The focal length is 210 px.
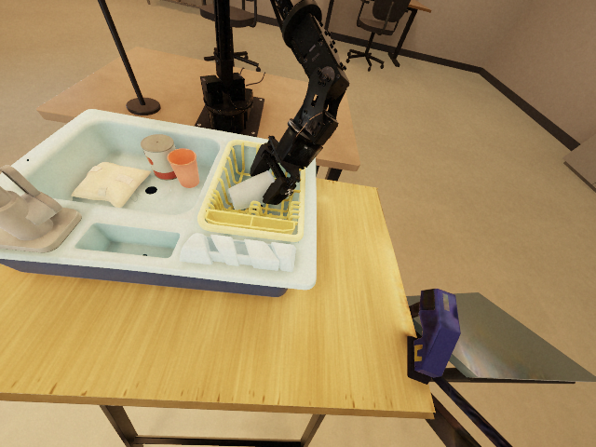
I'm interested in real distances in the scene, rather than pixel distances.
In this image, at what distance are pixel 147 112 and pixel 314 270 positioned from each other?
0.59 metres

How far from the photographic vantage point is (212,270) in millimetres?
230

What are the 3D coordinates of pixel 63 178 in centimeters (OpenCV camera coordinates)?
(-33.3, -6.4, 30.4)

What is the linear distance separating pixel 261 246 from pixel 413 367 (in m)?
0.25

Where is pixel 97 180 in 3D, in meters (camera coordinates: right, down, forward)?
(-0.303, -0.065, 0.322)

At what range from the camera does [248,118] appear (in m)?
0.59

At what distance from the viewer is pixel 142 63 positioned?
2.279 feet

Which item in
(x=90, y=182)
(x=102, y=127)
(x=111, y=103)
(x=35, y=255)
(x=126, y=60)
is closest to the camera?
(x=35, y=255)

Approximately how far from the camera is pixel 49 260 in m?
0.21

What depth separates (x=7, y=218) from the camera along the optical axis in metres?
0.19

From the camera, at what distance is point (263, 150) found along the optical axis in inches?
12.65

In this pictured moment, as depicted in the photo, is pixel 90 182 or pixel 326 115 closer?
pixel 326 115

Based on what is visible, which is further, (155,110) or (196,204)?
(155,110)

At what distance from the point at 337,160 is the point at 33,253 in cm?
54.3

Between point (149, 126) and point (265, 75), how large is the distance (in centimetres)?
60.6

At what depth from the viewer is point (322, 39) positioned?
0.746 ft

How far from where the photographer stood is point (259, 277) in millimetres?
235
